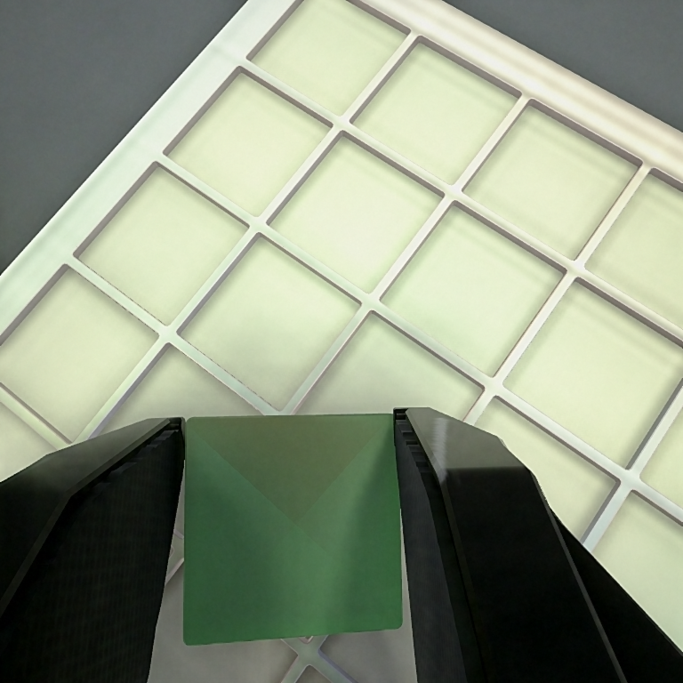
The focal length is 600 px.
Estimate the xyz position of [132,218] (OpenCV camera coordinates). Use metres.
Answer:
(-0.047, -0.027, 0.134)

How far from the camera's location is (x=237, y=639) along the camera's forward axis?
7.1cm

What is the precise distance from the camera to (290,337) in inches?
4.93

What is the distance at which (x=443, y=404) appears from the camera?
0.393 feet

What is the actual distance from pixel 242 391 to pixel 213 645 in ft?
0.155

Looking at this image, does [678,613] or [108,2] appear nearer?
[678,613]

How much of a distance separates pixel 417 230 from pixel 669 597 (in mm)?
85

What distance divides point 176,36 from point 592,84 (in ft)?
0.328

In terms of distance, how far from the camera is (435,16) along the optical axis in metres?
0.140

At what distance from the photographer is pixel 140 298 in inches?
5.09

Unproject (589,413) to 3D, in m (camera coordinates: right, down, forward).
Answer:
(0.049, 0.014, 0.118)

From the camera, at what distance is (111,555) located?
5.2cm

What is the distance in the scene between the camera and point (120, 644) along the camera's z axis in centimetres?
5.4

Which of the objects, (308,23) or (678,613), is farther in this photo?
(308,23)

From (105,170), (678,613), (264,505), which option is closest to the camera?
(264,505)

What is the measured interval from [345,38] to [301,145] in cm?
3.0

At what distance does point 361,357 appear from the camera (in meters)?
0.123
